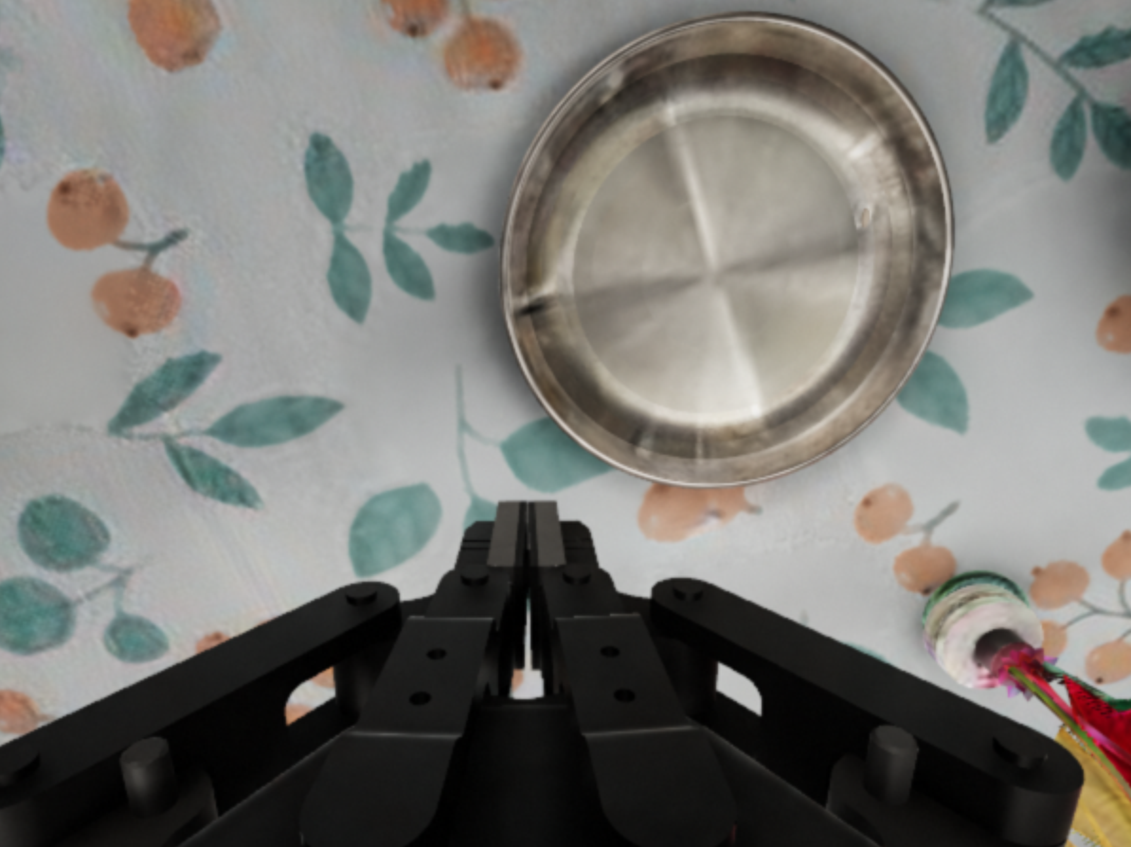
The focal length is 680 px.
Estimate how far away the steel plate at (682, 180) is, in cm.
19.8
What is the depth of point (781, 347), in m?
0.227
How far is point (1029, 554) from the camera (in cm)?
25.4
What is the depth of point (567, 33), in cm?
19.9
